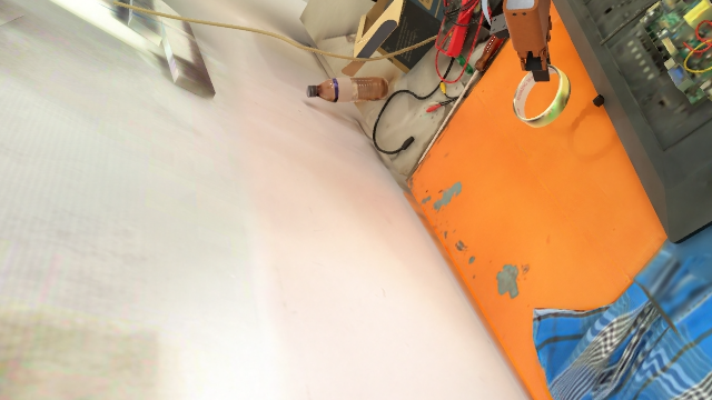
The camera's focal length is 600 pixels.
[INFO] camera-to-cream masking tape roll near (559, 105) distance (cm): 82.3
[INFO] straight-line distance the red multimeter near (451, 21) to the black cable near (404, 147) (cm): 28.0
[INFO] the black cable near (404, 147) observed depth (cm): 131.7
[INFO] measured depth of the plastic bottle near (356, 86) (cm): 143.4
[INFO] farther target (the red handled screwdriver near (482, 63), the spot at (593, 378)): red handled screwdriver near (482, 63)
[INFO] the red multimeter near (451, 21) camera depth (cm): 120.7
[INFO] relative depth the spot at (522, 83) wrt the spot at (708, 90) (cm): 20.1
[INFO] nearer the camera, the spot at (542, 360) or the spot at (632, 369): spot at (632, 369)
